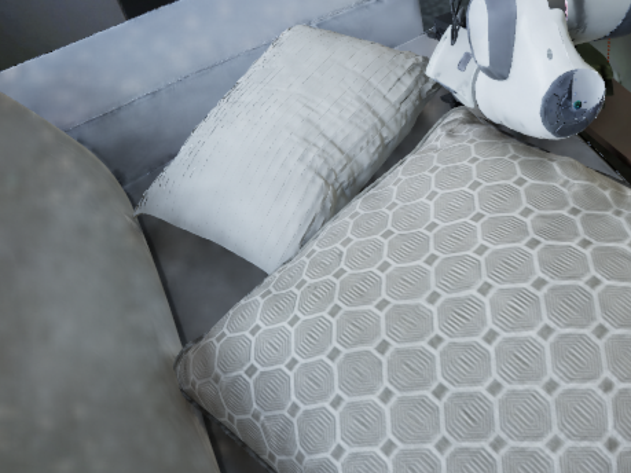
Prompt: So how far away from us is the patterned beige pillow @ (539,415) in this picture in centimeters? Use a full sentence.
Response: Seen from the camera, the patterned beige pillow @ (539,415) lies at a depth of 56.9 cm.

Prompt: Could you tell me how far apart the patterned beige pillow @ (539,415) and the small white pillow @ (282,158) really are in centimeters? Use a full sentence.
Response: The Euclidean distance from the patterned beige pillow @ (539,415) to the small white pillow @ (282,158) measures 43.2 cm.

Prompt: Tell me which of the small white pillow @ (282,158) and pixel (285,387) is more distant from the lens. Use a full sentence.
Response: Out of the small white pillow @ (282,158) and pixel (285,387), the one further from the camera is the small white pillow @ (282,158).

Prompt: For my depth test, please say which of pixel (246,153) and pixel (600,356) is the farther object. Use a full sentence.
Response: Ranking pixel (246,153) and pixel (600,356) by depth, the farther comes out as pixel (246,153).

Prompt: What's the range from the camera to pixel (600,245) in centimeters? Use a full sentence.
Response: The distance from the camera to pixel (600,245) is 63.4 cm.

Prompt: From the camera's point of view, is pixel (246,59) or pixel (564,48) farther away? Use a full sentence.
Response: Comparing pixel (246,59) and pixel (564,48), the more distant object is pixel (246,59).

